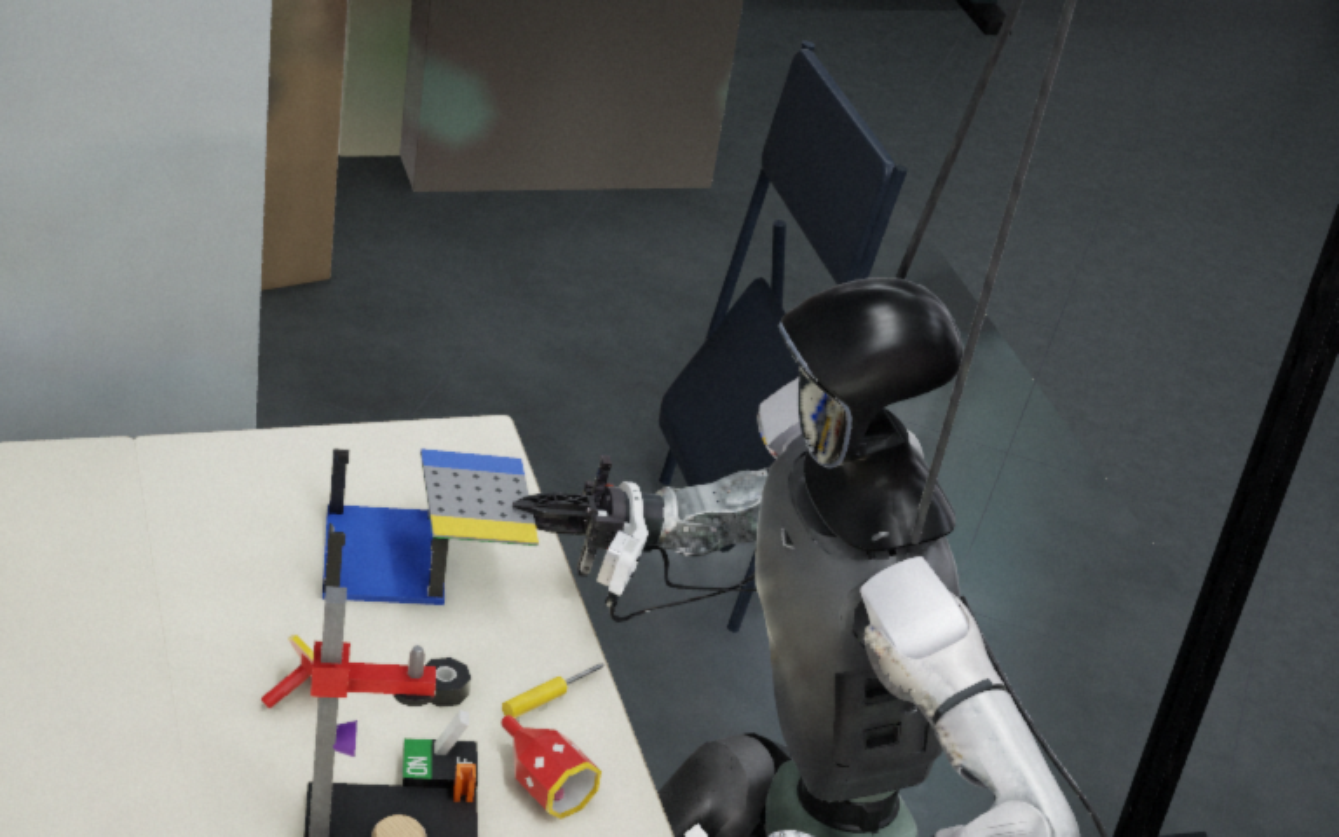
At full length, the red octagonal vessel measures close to eleven centimetres.
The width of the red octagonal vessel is six centimetres.
